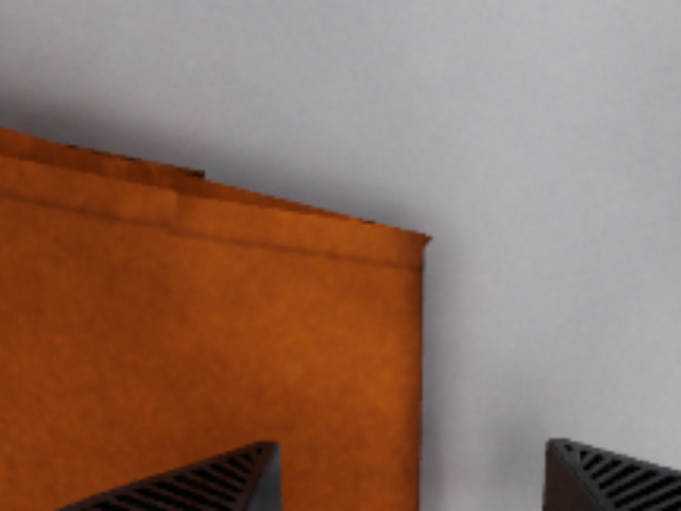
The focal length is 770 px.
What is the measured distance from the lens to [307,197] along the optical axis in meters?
0.14

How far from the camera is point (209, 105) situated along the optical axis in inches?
5.29

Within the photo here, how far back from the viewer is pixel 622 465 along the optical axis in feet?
0.33

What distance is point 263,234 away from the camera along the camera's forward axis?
12.8cm

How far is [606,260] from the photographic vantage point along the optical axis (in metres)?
0.14

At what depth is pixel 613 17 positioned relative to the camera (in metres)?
0.12

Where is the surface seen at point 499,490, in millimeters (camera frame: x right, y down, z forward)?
(34, 50, 157)

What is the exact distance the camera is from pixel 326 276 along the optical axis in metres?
0.13

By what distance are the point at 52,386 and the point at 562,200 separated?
10.0 centimetres

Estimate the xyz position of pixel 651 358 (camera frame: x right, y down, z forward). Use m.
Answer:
(0.062, 0.021, 0.145)

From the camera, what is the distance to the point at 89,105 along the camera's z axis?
135 mm

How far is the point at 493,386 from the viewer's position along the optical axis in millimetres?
149

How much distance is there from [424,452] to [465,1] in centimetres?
8.9

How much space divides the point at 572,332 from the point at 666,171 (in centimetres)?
3.6

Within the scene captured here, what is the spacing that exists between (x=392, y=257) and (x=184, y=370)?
4.2cm

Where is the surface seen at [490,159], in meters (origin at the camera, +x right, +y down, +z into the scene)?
(0.027, -0.017, 0.135)
